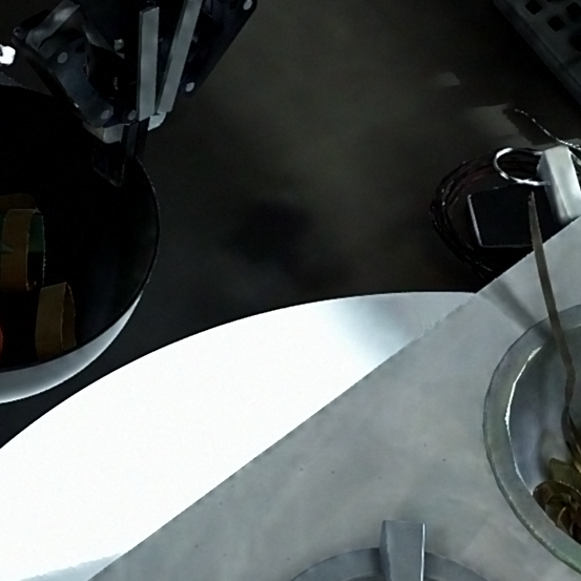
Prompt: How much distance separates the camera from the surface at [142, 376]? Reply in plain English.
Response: The depth is 131.1 centimetres.

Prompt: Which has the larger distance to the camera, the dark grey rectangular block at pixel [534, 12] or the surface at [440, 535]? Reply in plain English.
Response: It would be the dark grey rectangular block at pixel [534, 12].

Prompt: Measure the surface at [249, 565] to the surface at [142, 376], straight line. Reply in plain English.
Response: The distance is about 60.4 centimetres.

